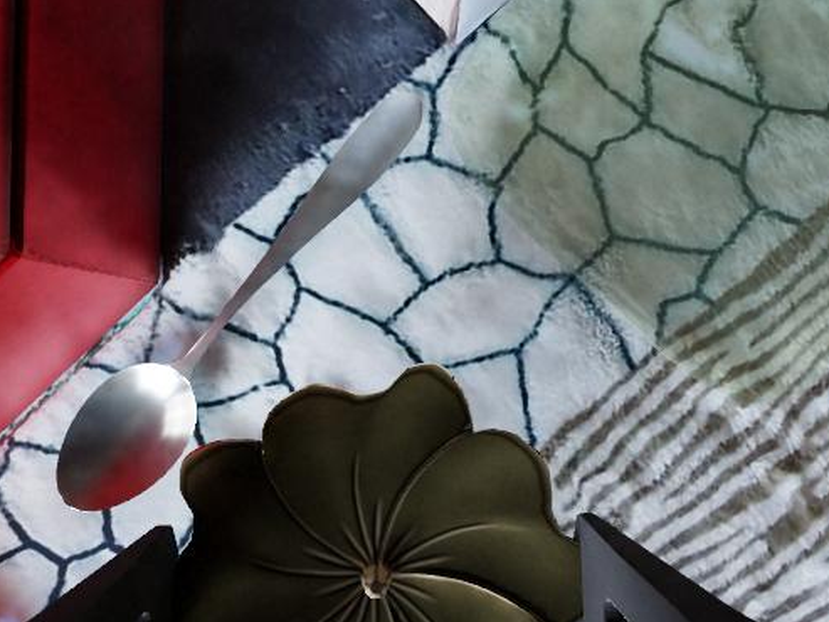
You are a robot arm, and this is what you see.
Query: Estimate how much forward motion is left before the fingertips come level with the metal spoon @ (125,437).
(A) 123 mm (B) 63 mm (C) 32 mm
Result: (C) 32 mm
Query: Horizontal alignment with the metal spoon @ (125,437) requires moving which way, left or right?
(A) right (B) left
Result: (B) left
